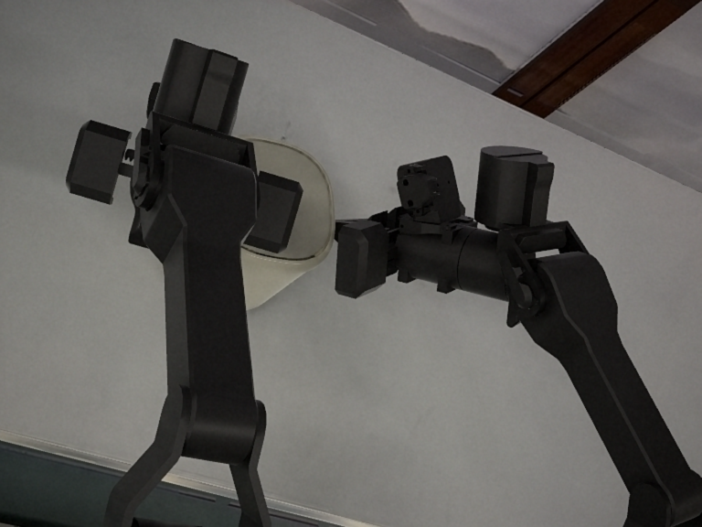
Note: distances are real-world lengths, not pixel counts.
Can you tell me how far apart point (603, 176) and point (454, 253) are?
1.880 feet

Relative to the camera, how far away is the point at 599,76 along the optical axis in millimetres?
1426

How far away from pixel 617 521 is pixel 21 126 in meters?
0.779

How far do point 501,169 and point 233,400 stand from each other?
383mm

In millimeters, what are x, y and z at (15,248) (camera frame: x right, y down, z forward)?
(-308, -14, 956)

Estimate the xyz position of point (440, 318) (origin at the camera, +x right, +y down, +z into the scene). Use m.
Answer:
(0.100, 0.062, 1.174)

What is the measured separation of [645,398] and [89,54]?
0.649 m

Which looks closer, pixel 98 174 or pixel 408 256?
pixel 98 174

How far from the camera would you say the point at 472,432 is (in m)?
1.137

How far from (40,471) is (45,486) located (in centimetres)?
2.4

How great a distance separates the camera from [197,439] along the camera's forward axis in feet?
1.794

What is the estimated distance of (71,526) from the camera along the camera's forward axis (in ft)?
5.363

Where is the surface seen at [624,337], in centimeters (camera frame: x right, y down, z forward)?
(34.5, 9.3, 131.1)

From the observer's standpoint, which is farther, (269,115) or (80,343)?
(269,115)

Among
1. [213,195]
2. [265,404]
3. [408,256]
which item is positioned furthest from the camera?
[265,404]

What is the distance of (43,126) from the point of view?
3.334 ft

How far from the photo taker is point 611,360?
815 mm

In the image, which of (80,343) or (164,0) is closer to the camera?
(80,343)

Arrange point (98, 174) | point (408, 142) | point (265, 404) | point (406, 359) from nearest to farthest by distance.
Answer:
point (98, 174) → point (265, 404) → point (406, 359) → point (408, 142)

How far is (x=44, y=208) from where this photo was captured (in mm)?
985

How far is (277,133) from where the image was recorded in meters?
1.157

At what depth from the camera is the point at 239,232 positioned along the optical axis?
0.659 meters

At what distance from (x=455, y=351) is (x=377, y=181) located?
21.5cm
